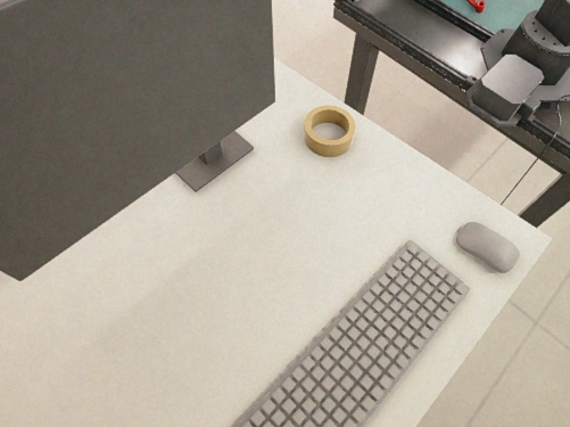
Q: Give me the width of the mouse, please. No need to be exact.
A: Approx. 5 cm.
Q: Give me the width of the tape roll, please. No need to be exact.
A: Approx. 9 cm.
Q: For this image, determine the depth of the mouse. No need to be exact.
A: Approx. 64 cm.
